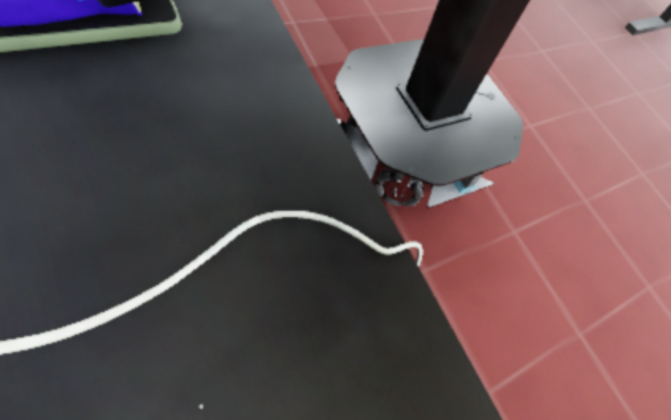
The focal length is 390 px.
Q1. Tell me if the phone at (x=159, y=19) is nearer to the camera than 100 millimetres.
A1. No.

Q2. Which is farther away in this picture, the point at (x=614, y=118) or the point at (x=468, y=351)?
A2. That's the point at (x=614, y=118).

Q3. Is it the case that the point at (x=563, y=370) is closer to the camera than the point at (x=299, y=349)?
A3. No.

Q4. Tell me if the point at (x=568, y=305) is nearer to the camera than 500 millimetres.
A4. No.

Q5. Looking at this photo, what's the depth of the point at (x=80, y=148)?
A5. Somewhere near 303 millimetres.

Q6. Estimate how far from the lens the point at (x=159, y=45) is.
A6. It's roughly 365 millimetres from the lens.

